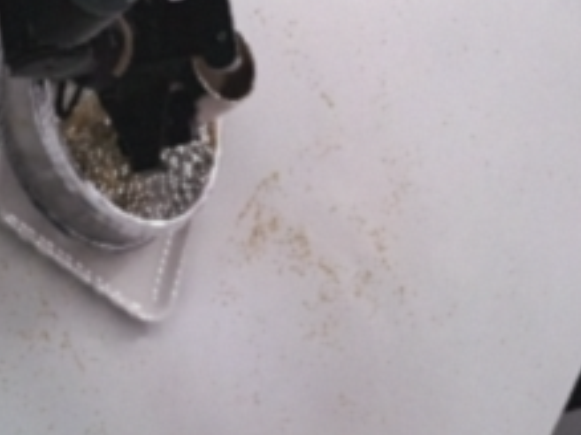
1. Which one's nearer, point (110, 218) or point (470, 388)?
point (110, 218)
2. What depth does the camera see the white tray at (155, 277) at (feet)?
6.3
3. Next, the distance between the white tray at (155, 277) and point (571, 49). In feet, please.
2.2
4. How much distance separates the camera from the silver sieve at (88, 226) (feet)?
6.1
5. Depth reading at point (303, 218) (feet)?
6.8
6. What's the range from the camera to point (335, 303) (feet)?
6.8
